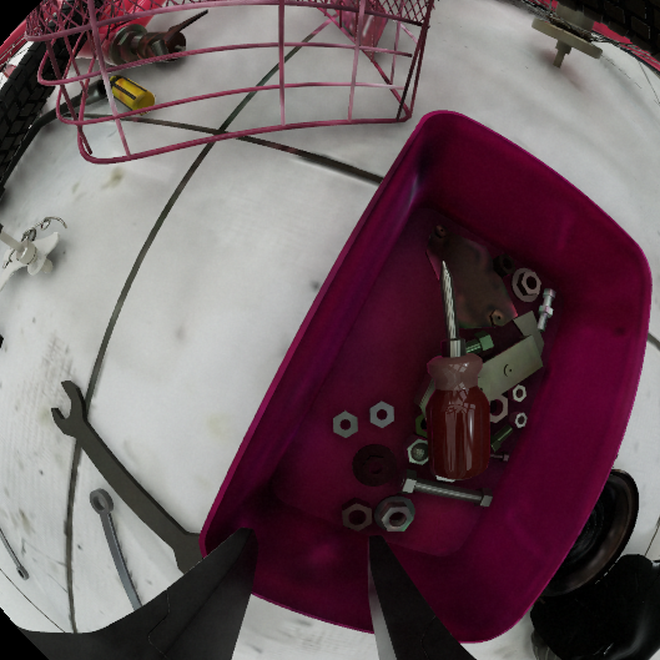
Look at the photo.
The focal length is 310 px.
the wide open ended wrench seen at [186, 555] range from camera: 13.8 cm
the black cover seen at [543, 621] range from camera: 11.4 cm
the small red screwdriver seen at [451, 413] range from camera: 11.6 cm
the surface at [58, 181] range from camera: 17.6 cm
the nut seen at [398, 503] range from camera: 14.2 cm
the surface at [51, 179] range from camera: 17.7 cm
